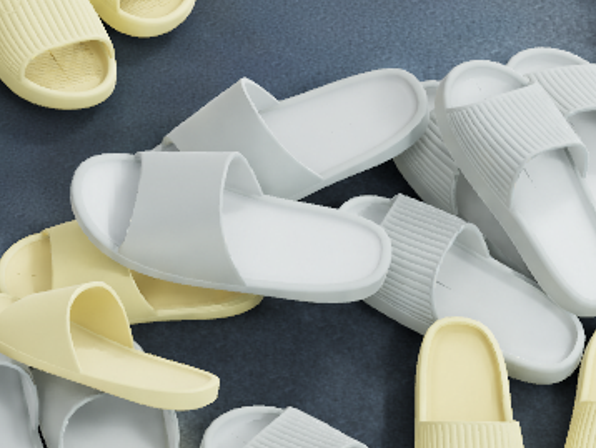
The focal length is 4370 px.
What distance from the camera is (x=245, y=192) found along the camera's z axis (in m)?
3.845

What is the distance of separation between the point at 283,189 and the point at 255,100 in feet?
0.372

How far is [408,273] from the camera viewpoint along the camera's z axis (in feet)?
12.561

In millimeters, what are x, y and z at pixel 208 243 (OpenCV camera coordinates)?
(-76, 17, 3746)

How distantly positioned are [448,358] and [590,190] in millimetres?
216

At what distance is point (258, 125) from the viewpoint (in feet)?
12.658

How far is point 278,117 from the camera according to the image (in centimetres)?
395.7

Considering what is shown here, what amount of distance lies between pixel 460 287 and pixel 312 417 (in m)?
0.222

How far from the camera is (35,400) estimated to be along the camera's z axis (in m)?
3.721

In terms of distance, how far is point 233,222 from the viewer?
3827mm

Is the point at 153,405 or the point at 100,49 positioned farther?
the point at 100,49

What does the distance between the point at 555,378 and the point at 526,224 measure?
139 mm

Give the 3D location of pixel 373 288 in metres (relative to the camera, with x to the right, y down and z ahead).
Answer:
(0.066, 0.056, 3.798)

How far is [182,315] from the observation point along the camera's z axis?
3.830 m

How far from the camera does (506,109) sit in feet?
12.650

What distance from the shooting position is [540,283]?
12.654 feet

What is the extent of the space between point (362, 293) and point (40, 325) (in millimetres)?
295

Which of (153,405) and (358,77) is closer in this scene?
(153,405)

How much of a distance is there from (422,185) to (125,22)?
31.7 cm

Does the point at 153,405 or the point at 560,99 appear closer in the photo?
the point at 153,405

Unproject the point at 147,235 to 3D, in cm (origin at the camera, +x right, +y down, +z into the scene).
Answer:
(-13.0, 1.0, 375.8)
